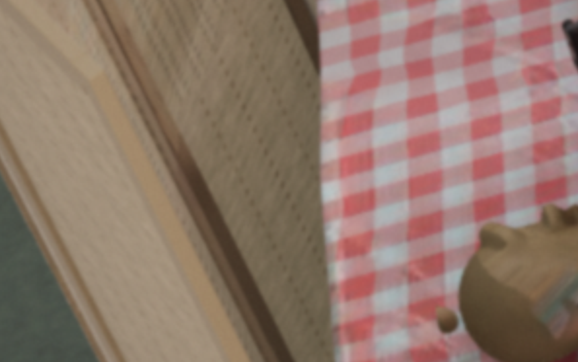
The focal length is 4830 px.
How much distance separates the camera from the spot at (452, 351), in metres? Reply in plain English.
Somewhere near 4.62 m.

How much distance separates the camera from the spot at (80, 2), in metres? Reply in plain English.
Somewhere near 4.96 m.

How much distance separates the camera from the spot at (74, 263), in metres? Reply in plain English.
Somewhere near 4.08 m.

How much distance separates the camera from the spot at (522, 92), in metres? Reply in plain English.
Somewhere near 4.88 m.

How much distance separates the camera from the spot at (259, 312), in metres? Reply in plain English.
Somewhere near 5.30 m.

